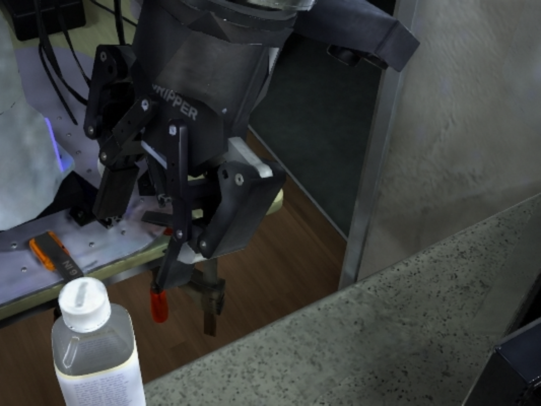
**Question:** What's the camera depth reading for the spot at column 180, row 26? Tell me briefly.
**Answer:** The camera is 12.3 in from the spot at column 180, row 26.

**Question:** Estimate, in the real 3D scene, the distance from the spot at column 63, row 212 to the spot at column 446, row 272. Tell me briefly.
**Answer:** 18.1 in

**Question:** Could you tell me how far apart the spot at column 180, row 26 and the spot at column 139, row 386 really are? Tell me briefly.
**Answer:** Estimated: 11.5 in.

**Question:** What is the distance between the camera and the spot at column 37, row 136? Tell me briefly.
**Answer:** Maybe 29.3 in.

